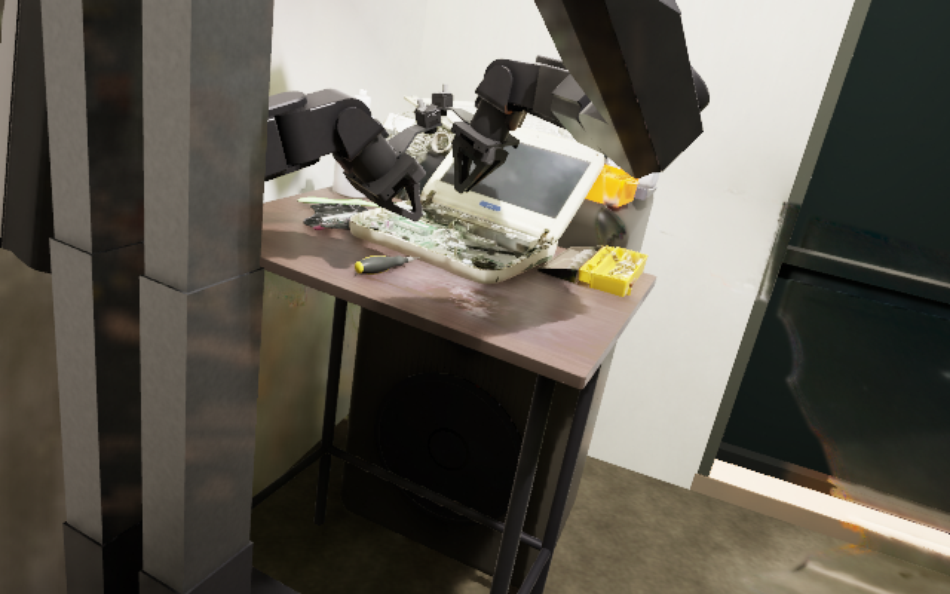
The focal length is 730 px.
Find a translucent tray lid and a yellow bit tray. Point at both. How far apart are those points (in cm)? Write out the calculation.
Translucent tray lid: pixel (567, 263), depth ≈ 112.8 cm
Yellow bit tray: pixel (593, 278), depth ≈ 104.0 cm
Difference in the image plane ≈ 3.5 cm
Depth difference = 112.8 - 104.0 = 8.8 cm
Straight-line distance = sqrt(difference in the image plane^2 + depth difference^2) = sqrt(3.5^2 + 8.8^2) = 9.5 cm
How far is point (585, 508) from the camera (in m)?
1.756
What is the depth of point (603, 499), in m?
1.799
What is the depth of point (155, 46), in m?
0.448
